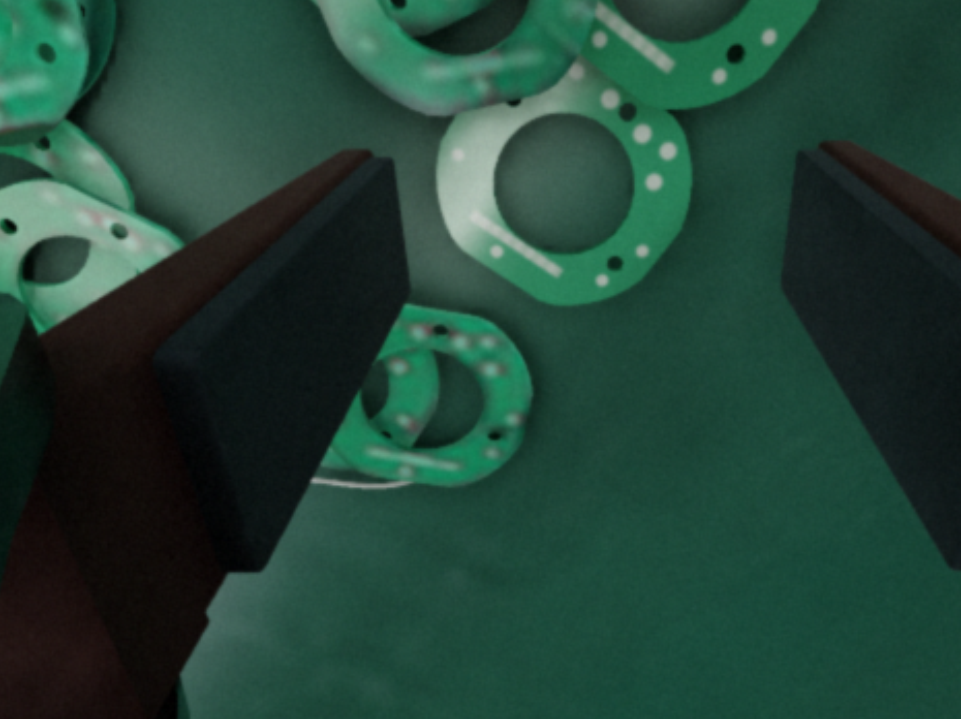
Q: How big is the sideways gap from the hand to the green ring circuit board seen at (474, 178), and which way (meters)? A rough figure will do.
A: Measured left/right from the fingertips, the green ring circuit board seen at (474, 178) sits 0.02 meters left.
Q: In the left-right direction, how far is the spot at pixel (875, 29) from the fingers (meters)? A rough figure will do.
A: Lining my fingers up with the spot at pixel (875, 29) takes a sideways move of 0.04 meters right.
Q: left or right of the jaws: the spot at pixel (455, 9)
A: To reach the spot at pixel (455, 9), the hand has to go left.
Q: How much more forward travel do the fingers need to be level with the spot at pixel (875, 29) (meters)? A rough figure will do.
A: The gripper's remaining advance to be level with the spot at pixel (875, 29) is 0.03 meters.
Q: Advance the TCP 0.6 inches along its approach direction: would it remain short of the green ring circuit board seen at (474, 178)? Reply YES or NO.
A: YES
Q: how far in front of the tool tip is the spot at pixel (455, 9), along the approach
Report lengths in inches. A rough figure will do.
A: The along-axis distance from the fingertips to the spot at pixel (455, 9) works out to 1 inch.
